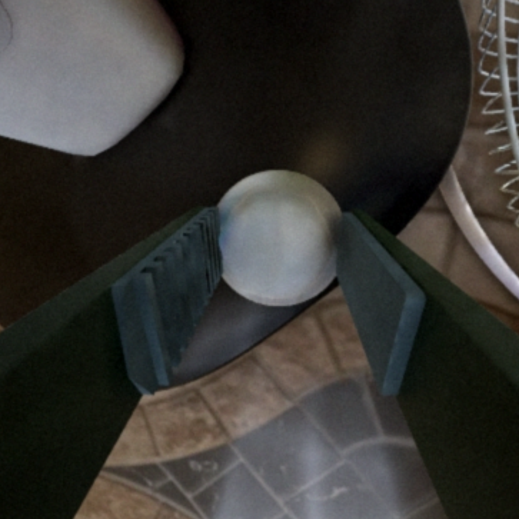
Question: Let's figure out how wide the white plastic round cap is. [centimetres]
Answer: Around 4.0 centimetres, I'd say.

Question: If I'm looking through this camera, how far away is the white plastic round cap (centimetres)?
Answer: Somewhere near 6.8 centimetres.

